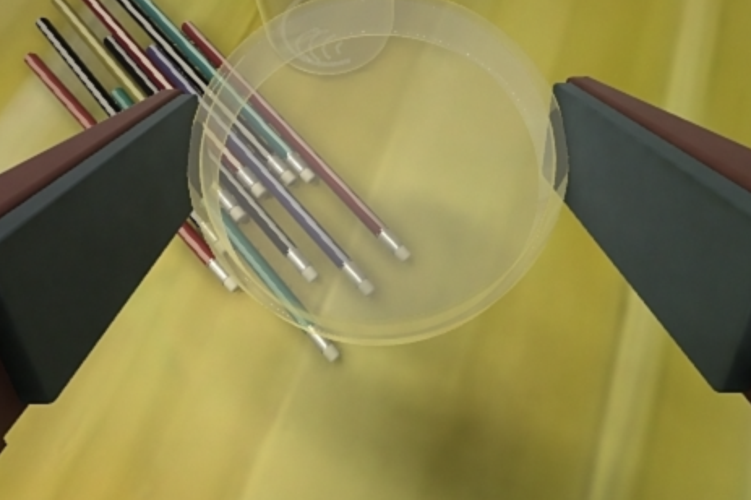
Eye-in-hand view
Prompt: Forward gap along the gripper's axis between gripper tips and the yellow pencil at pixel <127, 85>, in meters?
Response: ~0.154 m

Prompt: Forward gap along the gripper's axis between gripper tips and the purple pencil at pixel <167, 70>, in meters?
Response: ~0.162 m

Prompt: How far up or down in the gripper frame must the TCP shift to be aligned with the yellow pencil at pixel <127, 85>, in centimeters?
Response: Down 2.7 cm

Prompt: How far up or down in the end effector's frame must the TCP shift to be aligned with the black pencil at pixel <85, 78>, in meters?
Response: Down 0.025 m

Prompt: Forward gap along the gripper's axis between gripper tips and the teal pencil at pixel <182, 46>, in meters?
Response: ~0.174 m

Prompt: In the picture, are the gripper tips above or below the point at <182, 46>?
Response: Below

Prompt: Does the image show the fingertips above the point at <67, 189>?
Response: Yes

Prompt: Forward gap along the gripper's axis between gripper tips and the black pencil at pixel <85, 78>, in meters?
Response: ~0.159 m

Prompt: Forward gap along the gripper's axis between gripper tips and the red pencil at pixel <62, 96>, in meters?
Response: ~0.151 m

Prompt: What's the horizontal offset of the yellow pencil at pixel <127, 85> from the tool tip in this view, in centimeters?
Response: Left 13.1 cm

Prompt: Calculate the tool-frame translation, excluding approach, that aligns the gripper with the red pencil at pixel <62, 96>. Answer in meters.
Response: Left 0.165 m and down 0.032 m

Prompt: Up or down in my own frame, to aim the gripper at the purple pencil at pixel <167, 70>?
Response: Down

